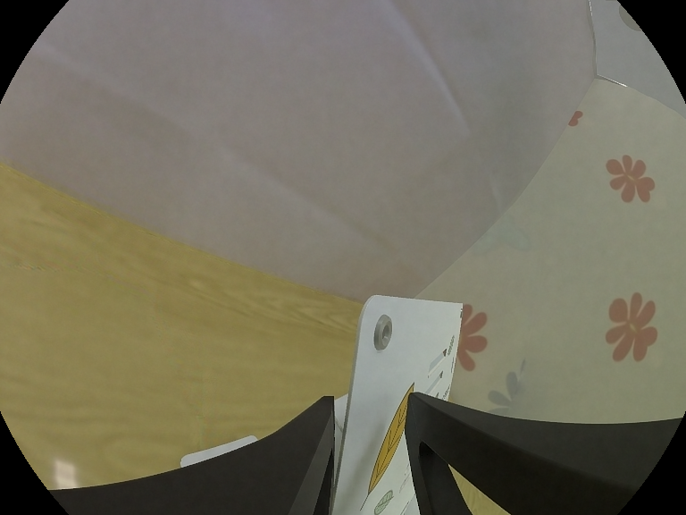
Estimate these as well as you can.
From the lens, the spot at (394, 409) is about 7.2 cm away.
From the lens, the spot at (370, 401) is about 5.6 cm away.
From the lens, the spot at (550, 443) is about 1.6 cm away.
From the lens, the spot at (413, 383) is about 8.8 cm away.
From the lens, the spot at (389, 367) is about 6.5 cm away.
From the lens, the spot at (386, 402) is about 6.6 cm away.
